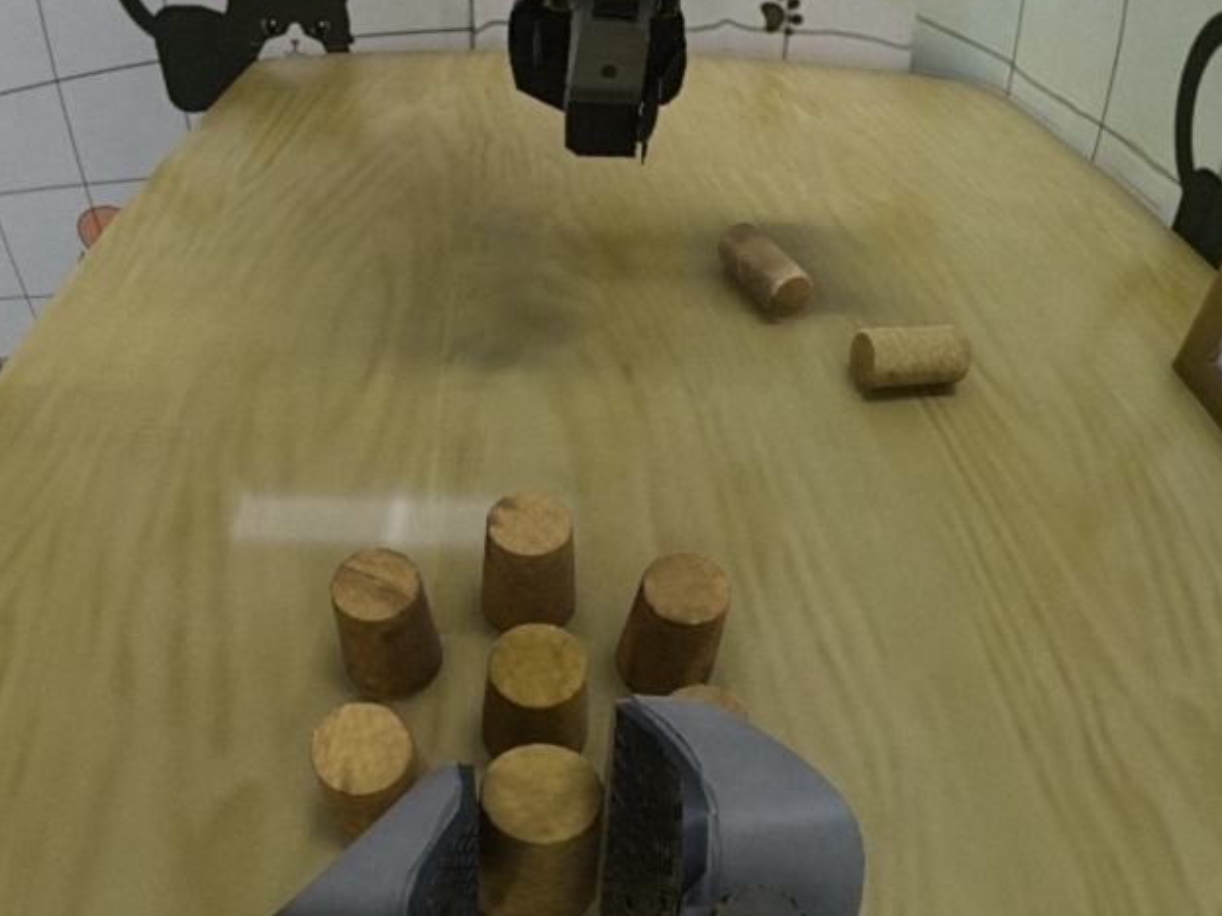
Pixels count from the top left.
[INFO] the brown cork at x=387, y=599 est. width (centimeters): 1.9
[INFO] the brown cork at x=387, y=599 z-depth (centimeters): 14.0
